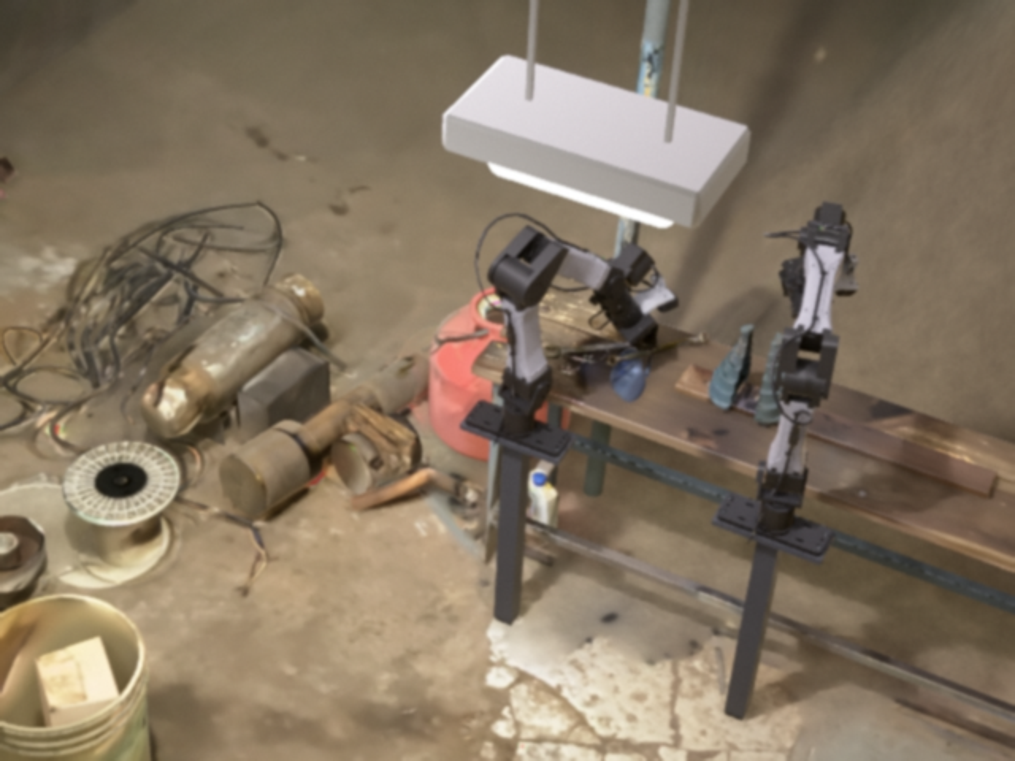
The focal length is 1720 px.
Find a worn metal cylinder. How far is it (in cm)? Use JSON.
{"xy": [176, 405], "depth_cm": 378.5}
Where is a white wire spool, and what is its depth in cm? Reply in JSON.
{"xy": [114, 504], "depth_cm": 355.8}
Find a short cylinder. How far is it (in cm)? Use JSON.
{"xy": [356, 471], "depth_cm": 384.3}
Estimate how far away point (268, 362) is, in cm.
397.2
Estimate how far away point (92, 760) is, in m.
2.98
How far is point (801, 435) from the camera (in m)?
2.93
